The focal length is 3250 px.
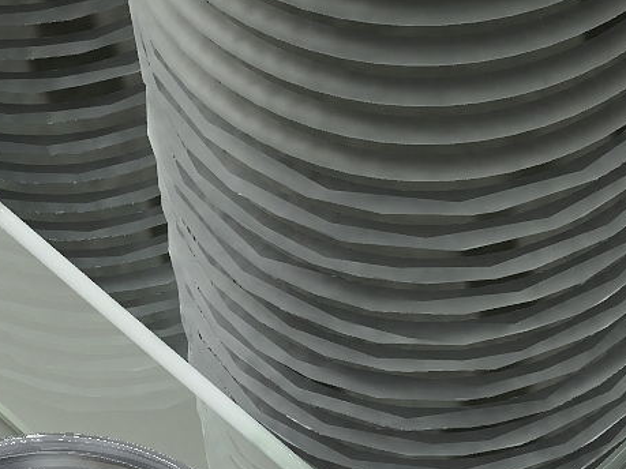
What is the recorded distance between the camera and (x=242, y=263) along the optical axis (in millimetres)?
470

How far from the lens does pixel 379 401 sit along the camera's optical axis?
489 millimetres

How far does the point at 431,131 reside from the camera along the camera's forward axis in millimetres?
414

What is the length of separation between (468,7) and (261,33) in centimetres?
3.3

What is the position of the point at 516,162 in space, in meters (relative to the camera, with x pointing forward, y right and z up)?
(0.422, 0.026, 0.009)

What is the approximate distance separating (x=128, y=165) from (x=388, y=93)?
6.21 inches

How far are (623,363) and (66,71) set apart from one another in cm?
10.8

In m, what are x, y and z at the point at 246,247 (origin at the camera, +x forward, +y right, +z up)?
(0.461, -0.010, -0.002)

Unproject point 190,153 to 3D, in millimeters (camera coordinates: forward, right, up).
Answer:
(458, -17, 11)

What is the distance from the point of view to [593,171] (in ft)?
1.416

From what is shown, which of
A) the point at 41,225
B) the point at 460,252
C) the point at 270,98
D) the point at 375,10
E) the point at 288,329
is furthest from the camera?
the point at 41,225

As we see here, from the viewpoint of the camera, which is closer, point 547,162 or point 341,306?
point 547,162

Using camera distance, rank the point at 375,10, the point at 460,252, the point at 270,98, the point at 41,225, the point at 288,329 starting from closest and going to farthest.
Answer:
the point at 375,10 < the point at 270,98 < the point at 460,252 < the point at 288,329 < the point at 41,225

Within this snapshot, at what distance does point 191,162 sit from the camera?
1.501 feet

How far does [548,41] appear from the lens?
1.306ft

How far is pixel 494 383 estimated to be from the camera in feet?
1.571

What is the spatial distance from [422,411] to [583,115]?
7.9cm

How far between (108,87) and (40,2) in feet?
0.092

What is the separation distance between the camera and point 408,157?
42.3 centimetres

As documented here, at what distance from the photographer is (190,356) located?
1.770 ft

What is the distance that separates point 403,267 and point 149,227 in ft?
0.443

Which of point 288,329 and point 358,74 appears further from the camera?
point 288,329

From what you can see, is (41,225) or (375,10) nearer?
(375,10)
